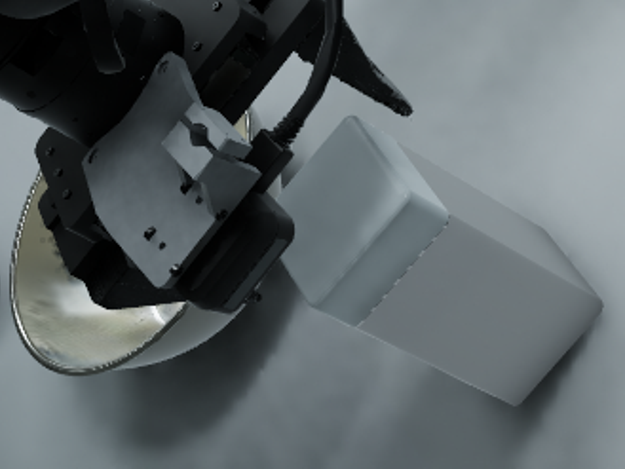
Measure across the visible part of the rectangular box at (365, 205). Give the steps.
Physical size ≈ 6.5 cm
Edge pixels: (296, 285), (407, 157)
Size in pixels = √((407 - 296)² + (285 - 157)²) = 169 px
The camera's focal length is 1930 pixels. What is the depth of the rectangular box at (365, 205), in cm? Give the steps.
Distance = focal length × physical size / size in pixels = 1930 × 6.5 / 169 = 74.2 cm
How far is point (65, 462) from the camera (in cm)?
98.3
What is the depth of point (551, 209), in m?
0.84
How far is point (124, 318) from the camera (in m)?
0.99
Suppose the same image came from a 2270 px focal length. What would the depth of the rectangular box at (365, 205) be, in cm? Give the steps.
Distance = focal length × physical size / size in pixels = 2270 × 6.5 / 169 = 87.3 cm
